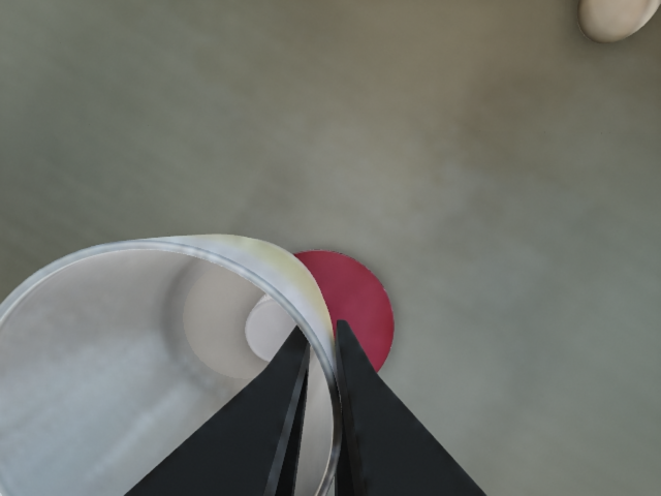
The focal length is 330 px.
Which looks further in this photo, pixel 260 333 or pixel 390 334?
pixel 390 334

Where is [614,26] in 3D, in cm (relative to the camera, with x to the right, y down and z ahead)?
(14.2, -11.1, 16.4)

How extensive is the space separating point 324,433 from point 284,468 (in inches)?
0.70

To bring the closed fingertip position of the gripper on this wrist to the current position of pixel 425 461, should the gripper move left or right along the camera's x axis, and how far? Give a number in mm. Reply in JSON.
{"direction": "right", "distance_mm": 16}

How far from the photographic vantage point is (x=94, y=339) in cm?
12.1

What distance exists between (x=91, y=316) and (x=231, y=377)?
2.86 inches

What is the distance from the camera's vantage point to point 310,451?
10.4 centimetres

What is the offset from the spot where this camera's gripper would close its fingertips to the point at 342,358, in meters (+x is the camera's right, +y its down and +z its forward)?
(0.005, -0.002, -0.030)

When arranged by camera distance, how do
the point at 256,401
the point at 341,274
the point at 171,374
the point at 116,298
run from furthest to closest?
the point at 341,274 → the point at 171,374 → the point at 116,298 → the point at 256,401

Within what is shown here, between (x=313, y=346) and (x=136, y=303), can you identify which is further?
(x=136, y=303)

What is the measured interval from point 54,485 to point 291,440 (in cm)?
7.3

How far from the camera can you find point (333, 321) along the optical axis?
0.19 meters

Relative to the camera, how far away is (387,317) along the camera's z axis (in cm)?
19.2

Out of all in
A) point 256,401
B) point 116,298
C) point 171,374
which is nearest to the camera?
point 256,401

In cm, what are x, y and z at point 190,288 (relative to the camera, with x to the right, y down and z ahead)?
(-6.9, 2.0, 16.1)

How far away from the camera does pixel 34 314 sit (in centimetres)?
9.0

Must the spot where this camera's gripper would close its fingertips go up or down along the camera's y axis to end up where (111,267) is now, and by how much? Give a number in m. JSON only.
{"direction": "up", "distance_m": 0.022}

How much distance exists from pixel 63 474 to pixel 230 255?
0.09 meters

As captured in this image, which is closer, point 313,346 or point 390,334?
point 313,346

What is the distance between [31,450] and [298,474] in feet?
0.26

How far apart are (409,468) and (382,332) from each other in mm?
147

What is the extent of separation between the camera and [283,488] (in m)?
0.08

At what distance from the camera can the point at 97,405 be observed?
119 millimetres

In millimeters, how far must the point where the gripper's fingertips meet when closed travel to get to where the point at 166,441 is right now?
81

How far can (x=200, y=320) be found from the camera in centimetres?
16.2

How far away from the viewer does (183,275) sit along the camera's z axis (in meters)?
0.16

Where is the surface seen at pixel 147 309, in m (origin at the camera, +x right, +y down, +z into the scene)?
(-0.083, 0.028, 0.148)
